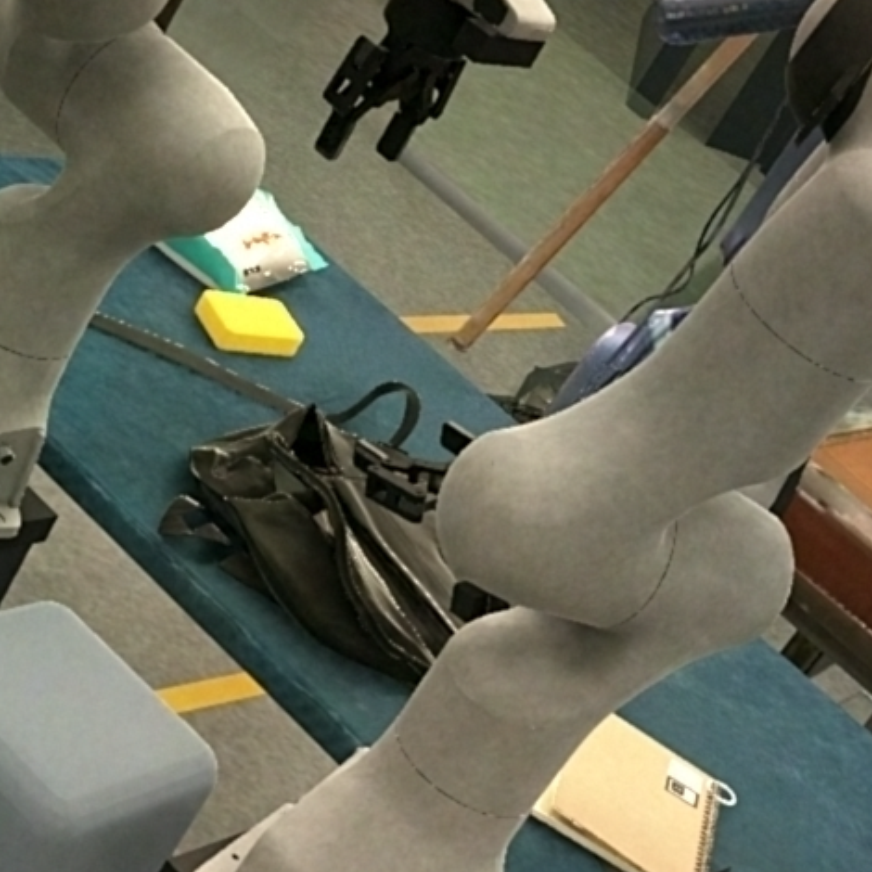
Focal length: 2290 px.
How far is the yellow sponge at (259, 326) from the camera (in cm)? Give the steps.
Real size ≈ 10.7 cm
Opposite edges: (198, 317), (300, 333)
Apparent size = √((300 − 198)² + (333 − 317)²) = 103 px
Depth = focal length × real size ÷ apparent size = 2290 × 10.7 ÷ 103 = 237.9 cm
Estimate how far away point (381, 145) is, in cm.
194.8
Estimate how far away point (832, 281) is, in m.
1.279
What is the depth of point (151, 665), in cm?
325.5
